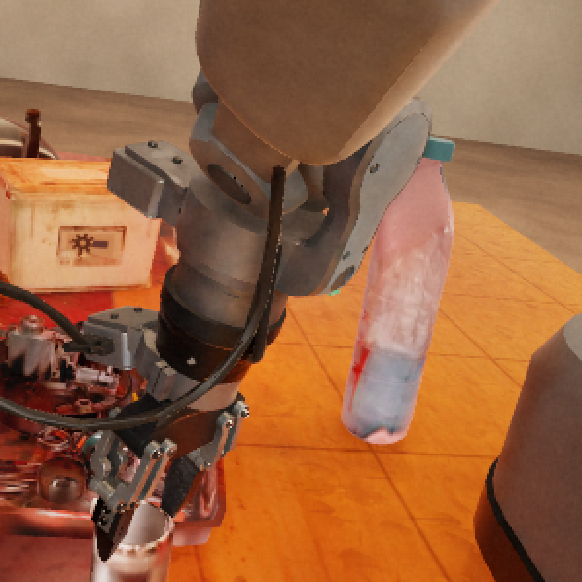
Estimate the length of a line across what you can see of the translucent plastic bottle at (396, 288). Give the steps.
Real size ≈ 8.0 cm
Edge pixels: (366, 282), (441, 297)
Apparent size = sqrt((441 - 366)^2 + (297 - 282)^2) = 76 px
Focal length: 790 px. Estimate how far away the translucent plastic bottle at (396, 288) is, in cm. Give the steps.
Distance from the camera = focal length * real size / apparent size = 790 * 8.0 / 76 = 83.2 cm
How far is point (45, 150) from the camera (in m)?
1.479
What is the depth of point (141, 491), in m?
0.443
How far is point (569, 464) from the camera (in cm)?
54.8
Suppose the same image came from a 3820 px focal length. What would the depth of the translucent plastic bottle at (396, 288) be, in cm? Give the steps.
Distance from the camera = focal length * real size / apparent size = 3820 * 8.0 / 76 = 402.1 cm
